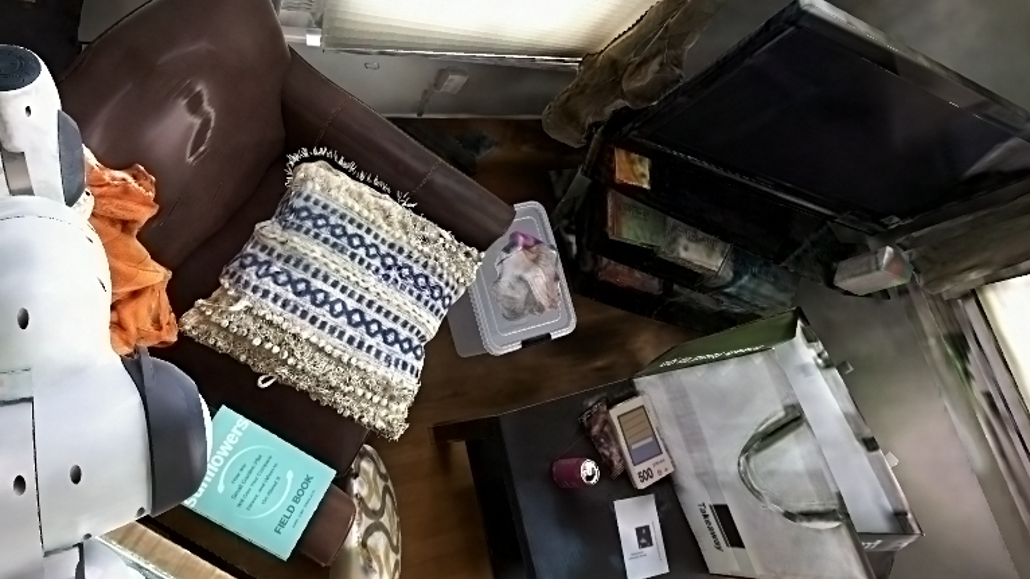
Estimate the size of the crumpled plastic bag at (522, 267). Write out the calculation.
Physical span: about 25.4 cm
Edges: (521, 232), (525, 314)
Span in the image = sqrt((525 - 521)^2 + (314 - 232)^2) = 82 px
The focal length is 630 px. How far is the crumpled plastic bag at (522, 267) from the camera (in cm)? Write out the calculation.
Depth = focal length * physical span / span in the image = 630 * 25.4 / 82 = 195.1 cm
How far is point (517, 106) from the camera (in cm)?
248.8
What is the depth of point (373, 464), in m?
1.562
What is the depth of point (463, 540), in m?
1.864
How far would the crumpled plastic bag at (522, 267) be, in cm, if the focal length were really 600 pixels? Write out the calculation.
Depth = focal length * physical span / span in the image = 600 * 25.4 / 82 = 185.9 cm
